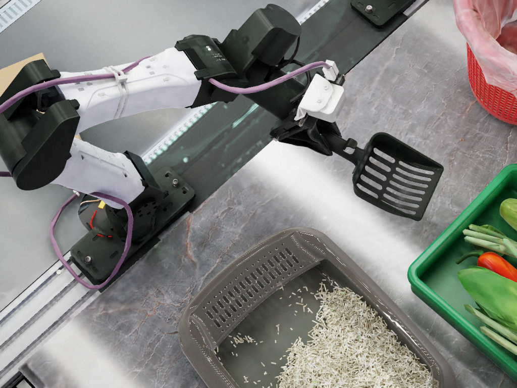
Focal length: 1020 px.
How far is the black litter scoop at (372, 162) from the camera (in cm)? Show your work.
Real span ≈ 10.2 cm
Edges: (356, 194), (388, 133)
Span in the image = √((388 − 356)² + (194 − 133)²) = 69 px
Depth = focal length × real span ÷ span in the image = 1020 × 10.2 ÷ 69 = 150.8 cm
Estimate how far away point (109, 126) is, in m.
1.627
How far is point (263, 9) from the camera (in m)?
1.293
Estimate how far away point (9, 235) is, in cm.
156.0
